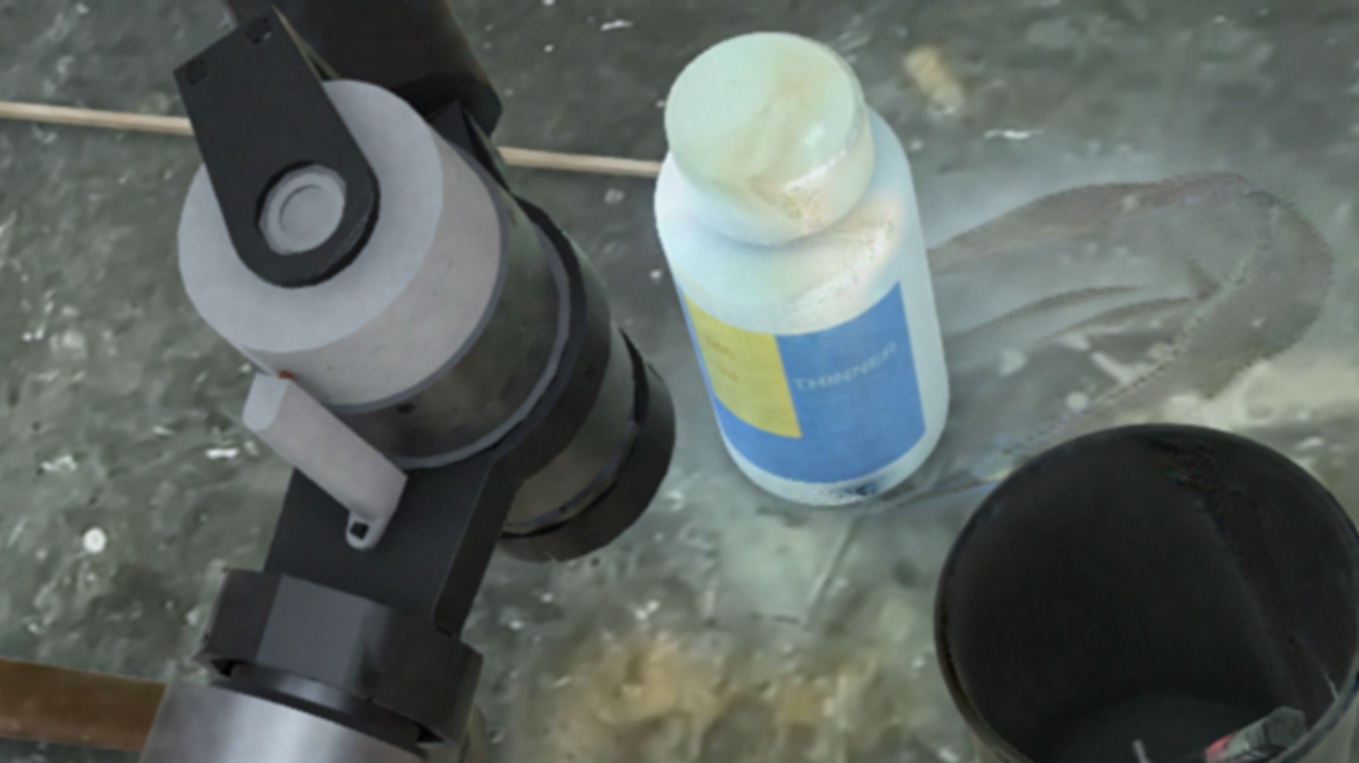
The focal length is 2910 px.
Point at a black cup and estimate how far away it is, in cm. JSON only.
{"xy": [1249, 598], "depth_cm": 75.4}
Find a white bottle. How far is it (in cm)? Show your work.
Pixel: (824, 391)
Edge pixels: (694, 342), (932, 286)
Size in the image = sqrt((932 - 694)^2 + (342 - 286)^2) = 244 px
Real size ≈ 6.8 cm
Depth = focal length * real size / size in the image = 2910 * 6.8 / 244 = 81.1 cm
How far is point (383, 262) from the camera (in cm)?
56.9
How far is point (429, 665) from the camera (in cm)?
60.5
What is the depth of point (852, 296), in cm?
77.6
